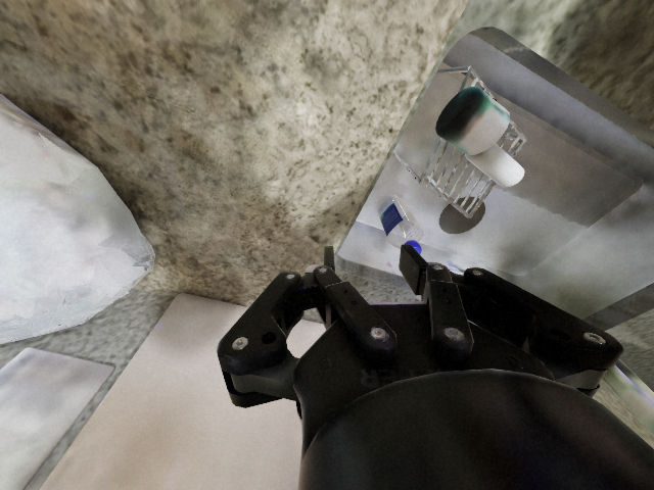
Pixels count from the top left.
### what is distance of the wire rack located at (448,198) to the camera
32.3 centimeters.

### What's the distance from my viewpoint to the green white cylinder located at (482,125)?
21.7 centimeters.

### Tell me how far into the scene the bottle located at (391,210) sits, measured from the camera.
46.1 centimeters.

